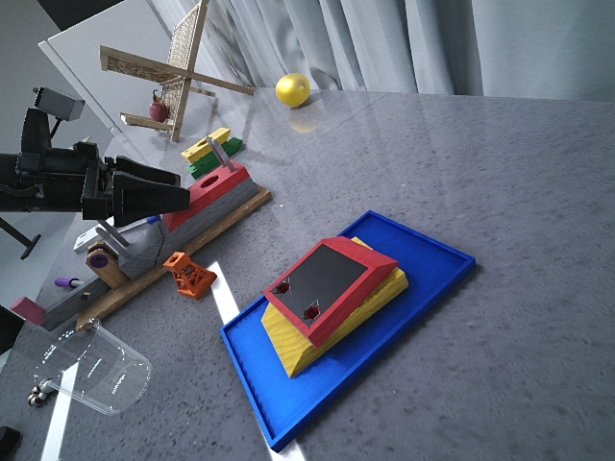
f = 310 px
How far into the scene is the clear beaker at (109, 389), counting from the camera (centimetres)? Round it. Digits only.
22
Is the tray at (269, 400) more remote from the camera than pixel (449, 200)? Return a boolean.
False
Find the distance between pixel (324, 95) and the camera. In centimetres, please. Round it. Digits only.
64
